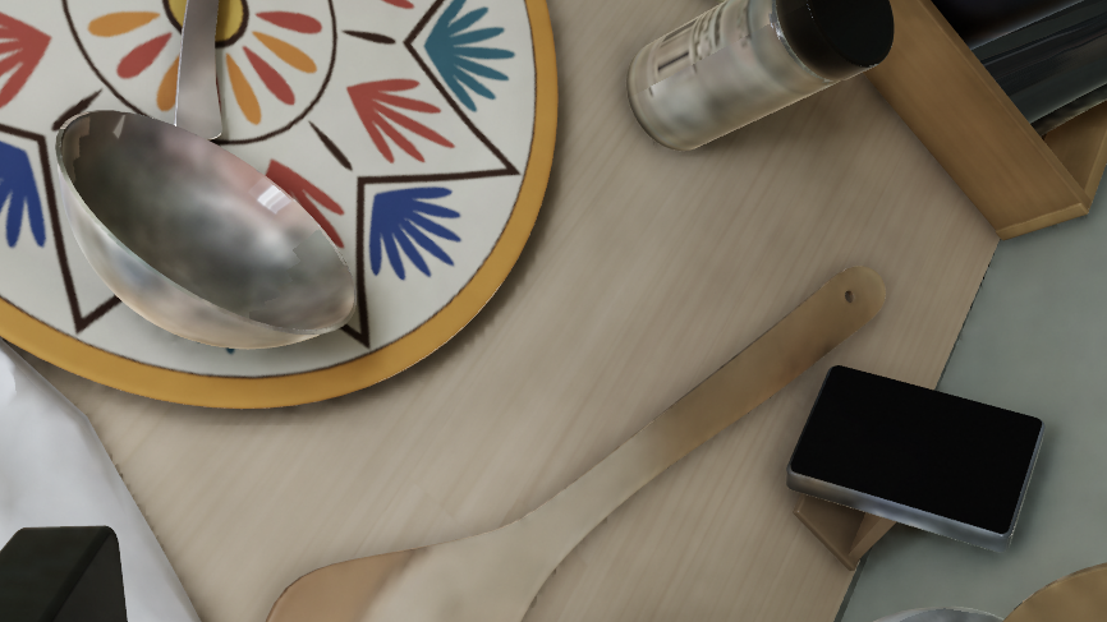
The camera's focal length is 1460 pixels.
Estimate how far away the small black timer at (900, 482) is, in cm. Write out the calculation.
Actual span ≈ 9.0 cm
Edge pixels: (792, 453), (1019, 514)
Apparent span = sqrt((1019 - 792)^2 + (514 - 453)^2) = 235 px
Distance from the camera = focal length * actual span / apparent span = 1460 * 9.0 / 235 = 55.9 cm
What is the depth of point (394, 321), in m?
0.484
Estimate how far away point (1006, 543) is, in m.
0.557
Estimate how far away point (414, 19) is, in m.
0.530
